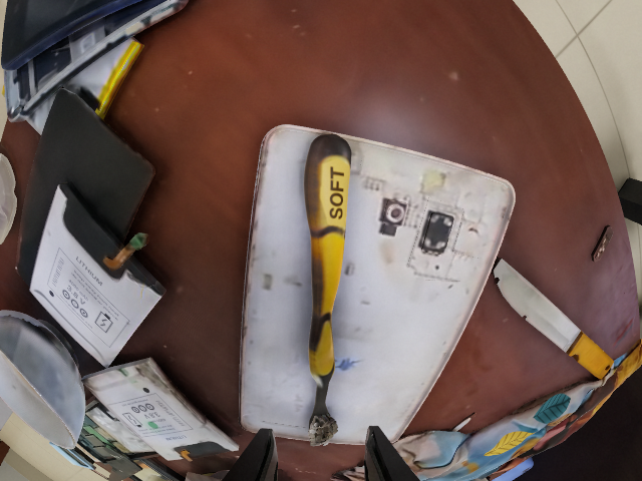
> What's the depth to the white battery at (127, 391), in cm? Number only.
13.8
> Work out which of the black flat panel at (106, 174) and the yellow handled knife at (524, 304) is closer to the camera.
black flat panel
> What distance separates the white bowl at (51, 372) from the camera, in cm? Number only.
10.7
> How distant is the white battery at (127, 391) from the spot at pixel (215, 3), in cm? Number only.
20.8
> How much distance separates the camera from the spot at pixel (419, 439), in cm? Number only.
16.6
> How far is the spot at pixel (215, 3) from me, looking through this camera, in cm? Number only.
8.5
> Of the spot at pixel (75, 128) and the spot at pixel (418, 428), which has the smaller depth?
spot at pixel (75, 128)
